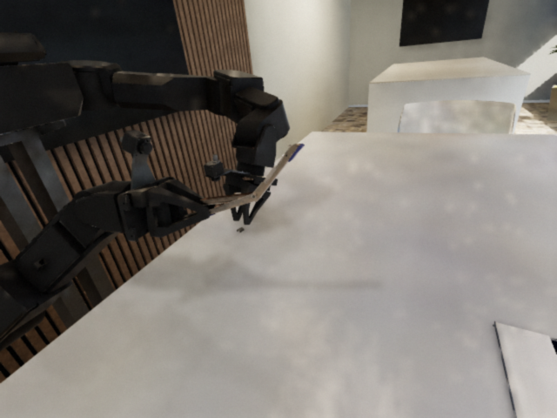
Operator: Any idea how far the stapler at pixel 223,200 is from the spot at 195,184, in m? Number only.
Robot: 2.125
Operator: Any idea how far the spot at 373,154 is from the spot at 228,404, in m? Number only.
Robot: 0.824
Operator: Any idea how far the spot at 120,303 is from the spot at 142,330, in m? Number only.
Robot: 0.079
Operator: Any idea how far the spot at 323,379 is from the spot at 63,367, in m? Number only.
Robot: 0.317
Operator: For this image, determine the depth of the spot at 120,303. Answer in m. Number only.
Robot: 0.448
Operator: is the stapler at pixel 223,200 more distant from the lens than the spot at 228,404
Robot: Yes.
